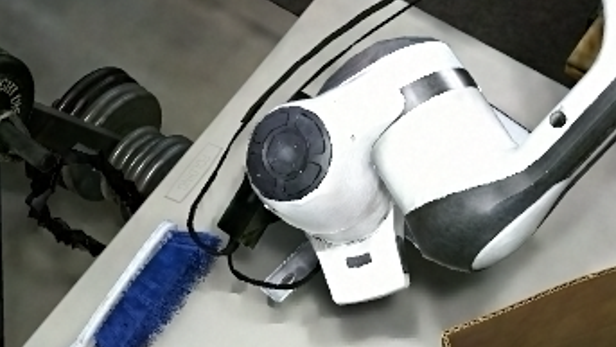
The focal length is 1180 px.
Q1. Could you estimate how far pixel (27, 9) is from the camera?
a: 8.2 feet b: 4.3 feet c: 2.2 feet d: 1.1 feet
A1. a

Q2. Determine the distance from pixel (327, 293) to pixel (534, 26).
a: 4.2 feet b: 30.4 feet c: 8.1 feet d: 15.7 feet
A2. a

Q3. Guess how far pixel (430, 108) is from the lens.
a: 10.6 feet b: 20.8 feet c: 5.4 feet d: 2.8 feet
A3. d

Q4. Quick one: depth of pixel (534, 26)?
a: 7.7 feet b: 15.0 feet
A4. a

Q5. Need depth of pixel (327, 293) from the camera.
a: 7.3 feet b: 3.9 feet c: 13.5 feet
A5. b

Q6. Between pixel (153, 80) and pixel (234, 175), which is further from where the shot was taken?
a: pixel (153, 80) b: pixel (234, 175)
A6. a

